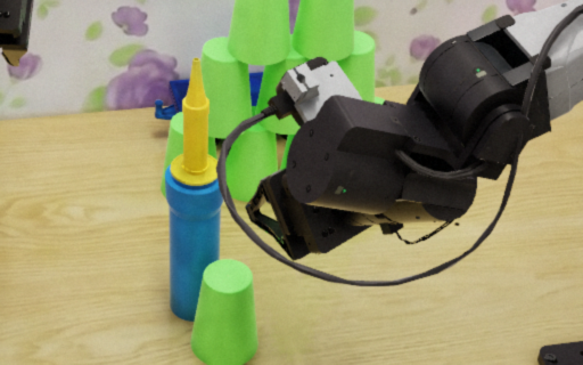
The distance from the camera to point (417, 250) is one hundred twenty-six centimetres.
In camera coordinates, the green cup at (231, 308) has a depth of one hundred nine centimetres.
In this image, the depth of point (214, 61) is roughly one hundred twenty centimetres.
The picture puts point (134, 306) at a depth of one hundred eighteen centimetres.
